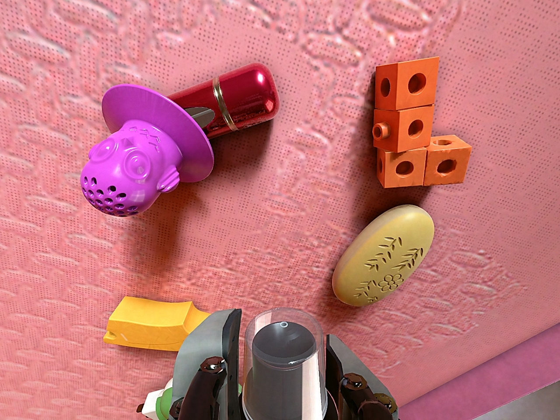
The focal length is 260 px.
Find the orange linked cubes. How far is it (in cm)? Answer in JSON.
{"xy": [414, 125], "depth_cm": 13.1}
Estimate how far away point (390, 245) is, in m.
0.150
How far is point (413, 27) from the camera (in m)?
0.124
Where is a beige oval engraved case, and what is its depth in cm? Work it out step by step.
Pixel: (383, 242)
Edges: (339, 300), (426, 212)
Size in pixels = √((426 − 339)² + (300 − 212)²) = 124 px
True size ≈ 7.7 cm
Depth = focal length × true size / size in pixels = 260 × 7.7 / 124 = 16.1 cm
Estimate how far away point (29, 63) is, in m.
0.131
